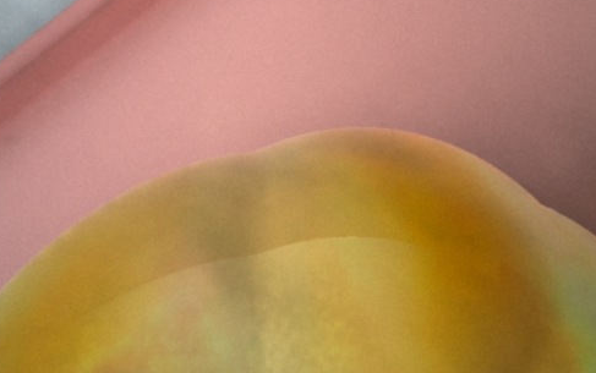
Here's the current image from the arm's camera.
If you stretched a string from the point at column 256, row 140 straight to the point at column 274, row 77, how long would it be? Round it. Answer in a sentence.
The actual distance between the point at column 256, row 140 and the point at column 274, row 77 is close to 1 centimeter.
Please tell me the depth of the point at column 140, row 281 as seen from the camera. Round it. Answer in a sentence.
From the lens, the point at column 140, row 281 is about 6 centimeters away.
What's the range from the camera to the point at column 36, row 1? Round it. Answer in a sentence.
The point at column 36, row 1 appears at a camera distance of 15 centimeters.
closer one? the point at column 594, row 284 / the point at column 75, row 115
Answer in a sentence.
Measured from the camera, the closer of the point at column 594, row 284 and the point at column 75, row 115 is the point at column 594, row 284.
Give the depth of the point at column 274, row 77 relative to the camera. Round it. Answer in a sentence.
The point at column 274, row 77 lies at roughly 14 centimeters from the camera.
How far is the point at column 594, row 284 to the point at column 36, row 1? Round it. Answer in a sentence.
Measured in 3D, the distance from the point at column 594, row 284 to the point at column 36, row 1 is 11 centimeters.
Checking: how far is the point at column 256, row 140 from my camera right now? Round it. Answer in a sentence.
The camera is separated from the point at column 256, row 140 by 14 centimeters.
